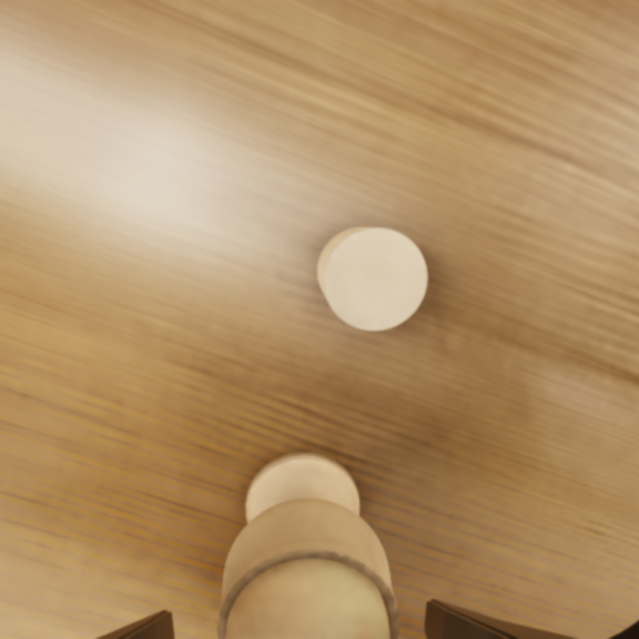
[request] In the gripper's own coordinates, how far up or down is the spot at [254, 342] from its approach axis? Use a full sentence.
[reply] The up/down move of the end effector in its own frame that lines it up with the spot at [254, 342] is 6.8 cm up.
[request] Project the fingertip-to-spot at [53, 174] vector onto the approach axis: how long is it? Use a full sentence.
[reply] The remaining forward travel before the fingers are even with the spot at [53, 174] is 5.6 cm.
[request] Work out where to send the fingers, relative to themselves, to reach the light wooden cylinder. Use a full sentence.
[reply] From the current fingertip position, the light wooden cylinder is reached by moving 2.4 cm to the right, 10.1 cm up and 2.3 cm forward.
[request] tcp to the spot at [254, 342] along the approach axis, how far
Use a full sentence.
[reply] For the fingertips to be even with the spot at [254, 342], the arm must advance 4.9 cm.
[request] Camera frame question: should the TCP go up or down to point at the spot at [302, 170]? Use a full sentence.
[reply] In my own camera frame, to point at the spot at [302, 170] I have to go up.
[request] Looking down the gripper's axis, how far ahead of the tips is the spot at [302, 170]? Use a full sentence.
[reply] Looking down the gripper's axis, the fingertips are behind the spot at [302, 170] by 5.6 cm.
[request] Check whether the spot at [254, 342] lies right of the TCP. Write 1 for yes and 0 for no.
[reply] 0
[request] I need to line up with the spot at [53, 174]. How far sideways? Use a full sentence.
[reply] The arm's lateral step to align the jaws with the spot at [53, 174] is 7.6 cm to the left.
